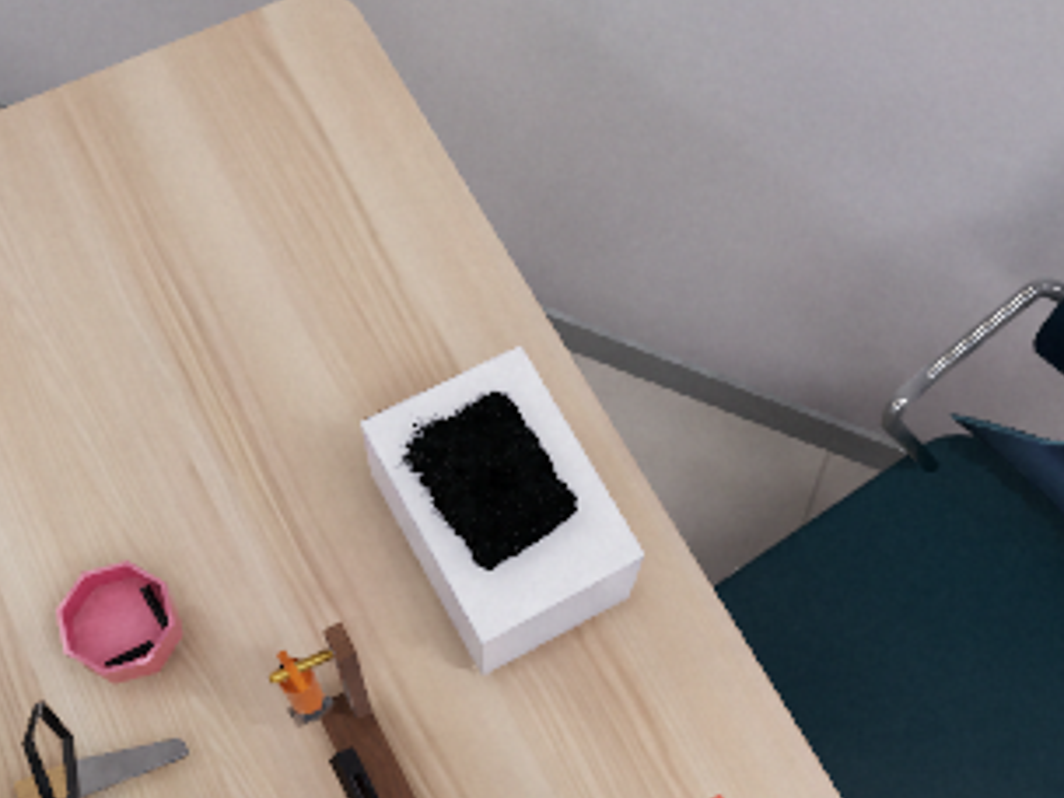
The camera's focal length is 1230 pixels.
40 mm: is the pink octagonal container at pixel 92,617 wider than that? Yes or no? Yes.
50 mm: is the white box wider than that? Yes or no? Yes.
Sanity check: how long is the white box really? 166 mm.
